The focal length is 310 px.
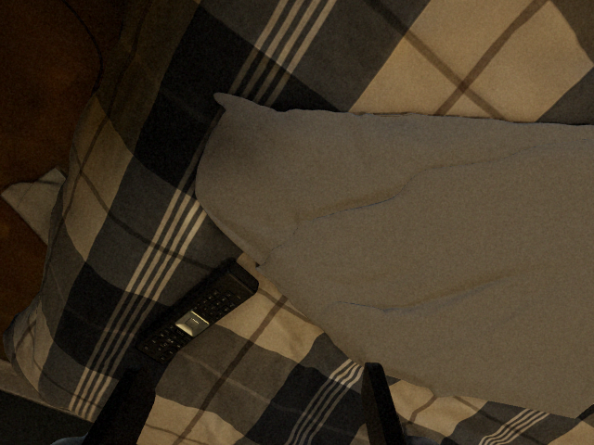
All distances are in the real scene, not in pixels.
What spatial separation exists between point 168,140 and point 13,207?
3.552 ft

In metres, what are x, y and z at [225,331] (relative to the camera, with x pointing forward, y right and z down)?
(0.426, -0.099, 0.149)

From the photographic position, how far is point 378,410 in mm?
102

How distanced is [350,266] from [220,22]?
10.72 inches

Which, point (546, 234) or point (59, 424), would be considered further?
point (59, 424)

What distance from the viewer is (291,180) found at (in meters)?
0.316

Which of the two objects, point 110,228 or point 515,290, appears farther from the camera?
point 515,290

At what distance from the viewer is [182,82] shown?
282 mm

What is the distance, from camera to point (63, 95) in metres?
0.874

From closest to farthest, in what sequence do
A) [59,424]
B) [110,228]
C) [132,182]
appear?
[132,182]
[110,228]
[59,424]

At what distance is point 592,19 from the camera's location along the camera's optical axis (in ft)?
0.823

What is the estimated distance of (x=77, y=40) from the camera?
812 mm

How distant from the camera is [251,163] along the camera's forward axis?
1.010 ft

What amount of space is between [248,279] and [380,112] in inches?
9.24

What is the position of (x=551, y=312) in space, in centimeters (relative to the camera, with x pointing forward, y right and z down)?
(39.2, 32.1, 11.4)

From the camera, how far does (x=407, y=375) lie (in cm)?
45.0

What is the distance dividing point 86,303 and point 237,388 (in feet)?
0.772
